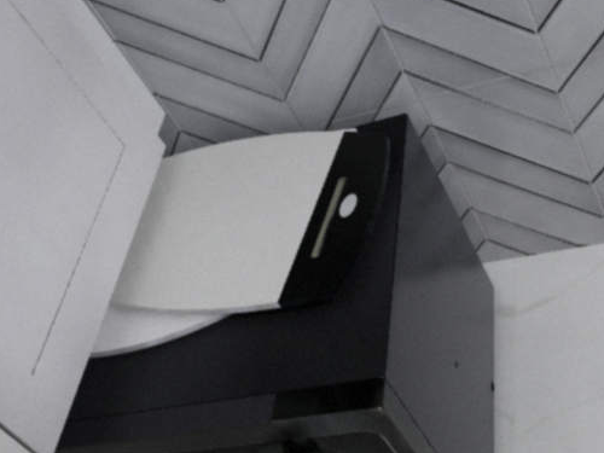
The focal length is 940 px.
Operator: For this image, determine the depth of point <542, 312>. In cm, please.
Robot: About 117.8 centimetres from the camera.
Operator: Measure point <542, 312> to the white black slab at <186, 259>, straight line. In cm, please.
Robot: Looks like 46.8 centimetres.
Operator: I'd like the distance from the camera to point <501, 335>. In cm, please.
Robot: Approximately 118.2 centimetres.
Operator: Give the depth of the white black slab at <186, 259> relative to the camera. In cm, please.
Robot: 98.5 centimetres.
Operator: Checking: how far is point <137, 54> from point <474, 112> in cm?
Robot: Just about 39.6 centimetres.
Operator: Tell me how far into the scene point <41, 272> sits, measured from the camera. In cm, please.
Robot: About 88.0 centimetres from the camera.
Operator: What's the distance from my viewpoint to point <103, 180> in cm?
Robot: Maybe 99.2 centimetres.
